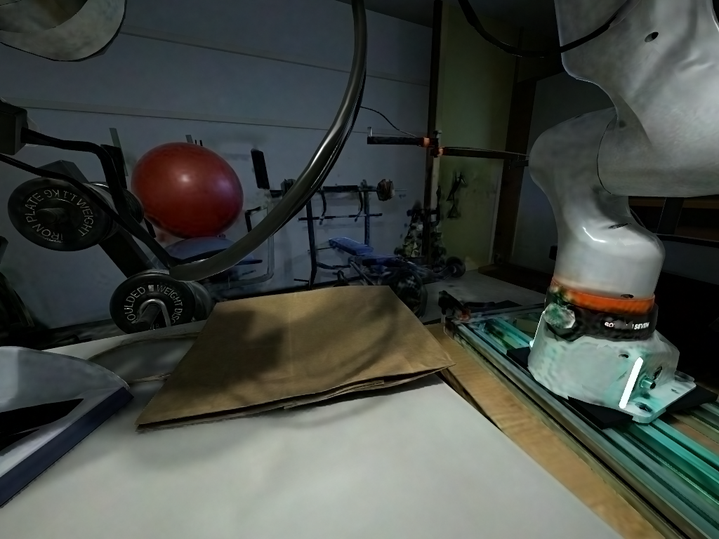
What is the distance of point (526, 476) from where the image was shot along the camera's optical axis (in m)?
0.198

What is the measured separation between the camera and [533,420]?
1.378ft

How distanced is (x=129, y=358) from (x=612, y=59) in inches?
24.97

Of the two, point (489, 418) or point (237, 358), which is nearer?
point (237, 358)

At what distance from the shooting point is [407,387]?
0.944 ft

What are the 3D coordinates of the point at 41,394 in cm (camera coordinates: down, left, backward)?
(12.5, 31.9, -27.8)

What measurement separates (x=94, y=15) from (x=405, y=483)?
1.235ft

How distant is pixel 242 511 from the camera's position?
0.590 feet

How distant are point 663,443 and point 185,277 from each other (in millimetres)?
540

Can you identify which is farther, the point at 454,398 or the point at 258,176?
the point at 258,176

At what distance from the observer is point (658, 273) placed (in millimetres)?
343

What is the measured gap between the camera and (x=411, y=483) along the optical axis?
0.195m

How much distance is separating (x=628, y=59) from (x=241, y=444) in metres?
0.501

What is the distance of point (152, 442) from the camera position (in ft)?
0.757

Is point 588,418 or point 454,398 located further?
point 588,418

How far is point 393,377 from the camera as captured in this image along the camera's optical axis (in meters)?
0.281

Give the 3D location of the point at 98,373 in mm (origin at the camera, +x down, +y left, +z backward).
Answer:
(106, 266, -283)
